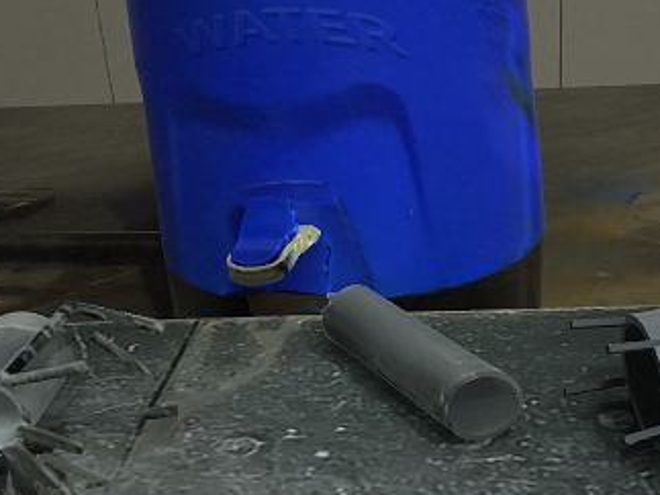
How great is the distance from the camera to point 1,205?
1.065 meters

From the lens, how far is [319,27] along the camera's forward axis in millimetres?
556

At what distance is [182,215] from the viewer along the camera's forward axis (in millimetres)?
641

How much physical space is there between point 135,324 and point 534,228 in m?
0.412

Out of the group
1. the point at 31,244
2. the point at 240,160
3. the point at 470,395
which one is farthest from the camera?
the point at 31,244

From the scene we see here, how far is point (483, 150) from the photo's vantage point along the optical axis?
1.990 ft

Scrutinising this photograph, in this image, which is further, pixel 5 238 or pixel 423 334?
pixel 5 238

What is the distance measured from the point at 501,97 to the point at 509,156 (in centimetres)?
3.6

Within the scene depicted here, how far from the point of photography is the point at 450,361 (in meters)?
0.281

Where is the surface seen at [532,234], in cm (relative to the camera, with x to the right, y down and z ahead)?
(12.7, -0.9, 65.8)

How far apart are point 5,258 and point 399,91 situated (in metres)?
0.494

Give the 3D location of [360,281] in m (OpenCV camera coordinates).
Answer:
(0.018, 0.020, 0.621)

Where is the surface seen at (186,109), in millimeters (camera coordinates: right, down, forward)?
(-79, -77, 608)

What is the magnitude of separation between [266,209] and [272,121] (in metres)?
0.048

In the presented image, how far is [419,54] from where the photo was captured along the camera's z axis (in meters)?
0.569

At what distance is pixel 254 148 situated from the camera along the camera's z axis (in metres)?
0.593

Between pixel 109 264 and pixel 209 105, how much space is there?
364mm

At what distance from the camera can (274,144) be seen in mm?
588

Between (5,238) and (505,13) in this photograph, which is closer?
(505,13)

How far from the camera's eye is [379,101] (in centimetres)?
57.5

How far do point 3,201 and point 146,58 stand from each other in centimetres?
50.3

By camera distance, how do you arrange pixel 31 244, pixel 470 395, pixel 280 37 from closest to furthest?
pixel 470 395, pixel 280 37, pixel 31 244

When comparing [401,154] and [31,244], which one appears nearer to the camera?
[401,154]
